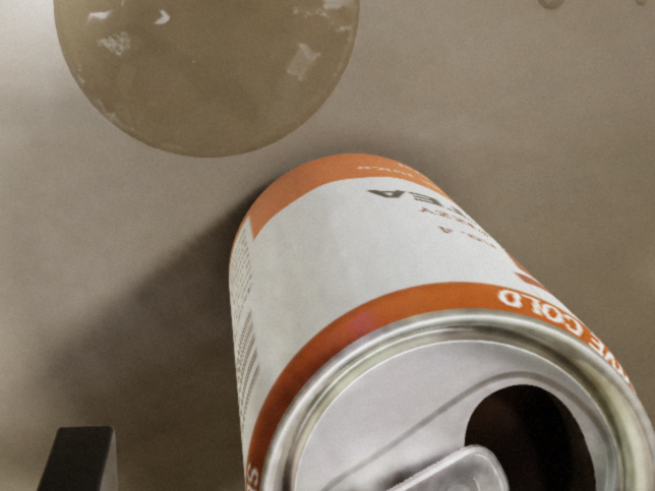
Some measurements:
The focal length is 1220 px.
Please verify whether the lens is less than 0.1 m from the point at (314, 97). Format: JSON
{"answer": false}
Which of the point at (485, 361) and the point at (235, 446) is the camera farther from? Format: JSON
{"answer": "point at (235, 446)"}
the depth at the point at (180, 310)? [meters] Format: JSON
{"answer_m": 0.290}
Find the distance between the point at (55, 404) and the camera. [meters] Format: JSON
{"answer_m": 0.292}
